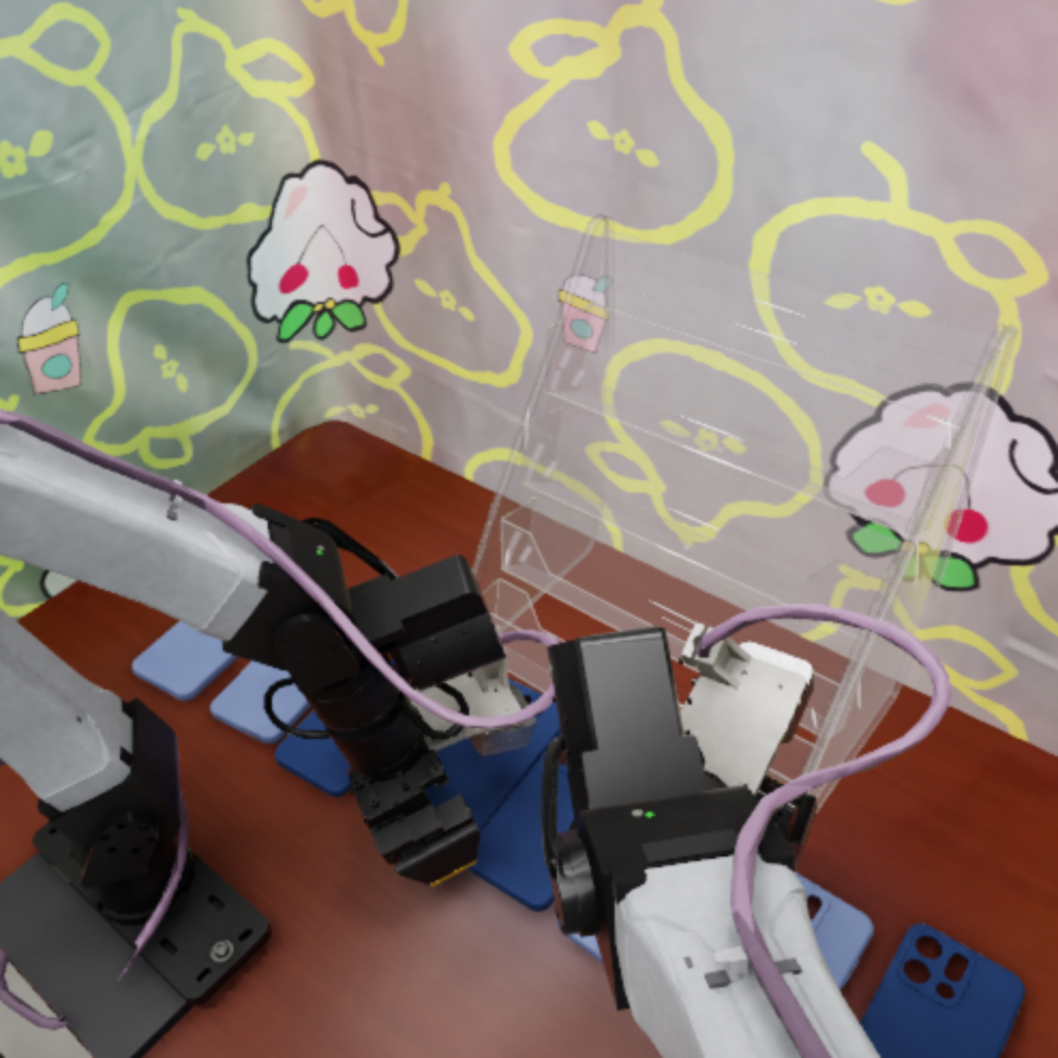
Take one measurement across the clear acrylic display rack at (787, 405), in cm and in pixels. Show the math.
Physical size: about 32.9 cm
Edges: (522, 416), (956, 533)
Size in pixels = sqrt((956 - 522)^2 + (533 - 416)^2) = 449 px
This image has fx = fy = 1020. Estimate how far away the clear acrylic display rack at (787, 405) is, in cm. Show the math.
Distance = focal length * physical size / size in pixels = 1020 * 32.9 / 449 = 74.7 cm
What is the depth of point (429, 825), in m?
0.66
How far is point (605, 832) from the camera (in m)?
0.38
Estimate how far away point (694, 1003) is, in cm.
29.3
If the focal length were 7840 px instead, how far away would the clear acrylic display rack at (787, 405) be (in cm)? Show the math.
Distance = focal length * physical size / size in pixels = 7840 * 32.9 / 449 = 574.5 cm
